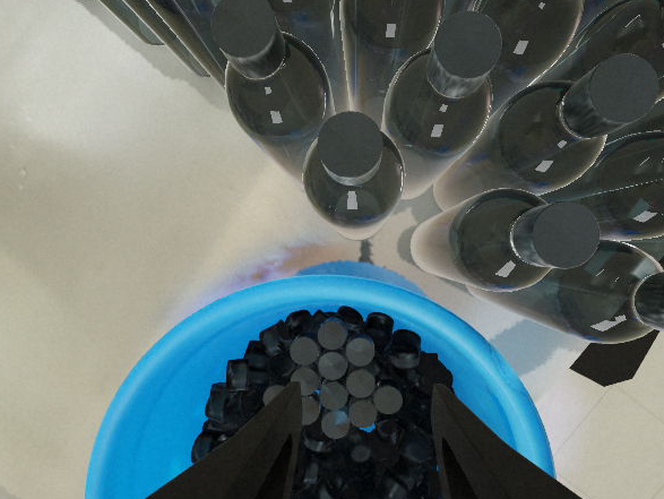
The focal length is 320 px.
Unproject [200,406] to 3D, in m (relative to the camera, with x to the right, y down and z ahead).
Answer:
(-0.127, 0.156, 0.323)

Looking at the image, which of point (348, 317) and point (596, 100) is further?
point (348, 317)

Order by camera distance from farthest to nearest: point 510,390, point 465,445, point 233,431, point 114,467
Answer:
point 233,431
point 114,467
point 510,390
point 465,445

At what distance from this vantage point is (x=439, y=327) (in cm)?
22.1

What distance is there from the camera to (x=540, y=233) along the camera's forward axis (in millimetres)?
126

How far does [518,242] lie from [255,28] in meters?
0.15

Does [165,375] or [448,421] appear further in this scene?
[165,375]

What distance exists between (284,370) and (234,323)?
0.358ft

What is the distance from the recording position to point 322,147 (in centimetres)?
13.8

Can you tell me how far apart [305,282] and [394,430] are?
0.728 ft

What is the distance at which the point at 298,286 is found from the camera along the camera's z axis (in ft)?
0.74

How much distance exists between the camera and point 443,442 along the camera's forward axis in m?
0.09

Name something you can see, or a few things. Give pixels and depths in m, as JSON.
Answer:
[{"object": "capped smoky bottle", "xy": [459, 255], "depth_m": 0.180}]

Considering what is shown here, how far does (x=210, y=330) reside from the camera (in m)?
0.24

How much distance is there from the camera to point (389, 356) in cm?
33.5

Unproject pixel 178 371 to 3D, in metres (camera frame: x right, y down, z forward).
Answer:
(-0.116, 0.094, 0.253)

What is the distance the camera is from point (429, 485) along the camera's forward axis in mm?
301

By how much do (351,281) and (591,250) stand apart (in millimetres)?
138
